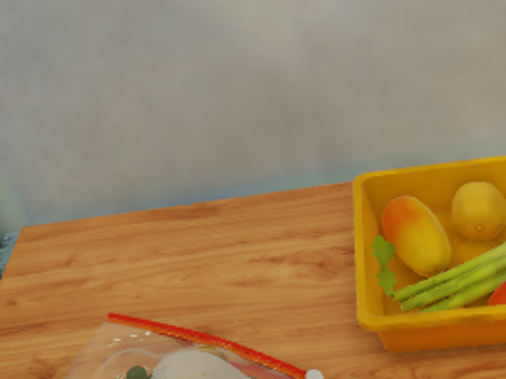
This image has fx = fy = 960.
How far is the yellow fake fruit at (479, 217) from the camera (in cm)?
109.5
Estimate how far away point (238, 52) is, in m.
1.21
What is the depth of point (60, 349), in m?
1.10
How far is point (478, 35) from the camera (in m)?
1.18
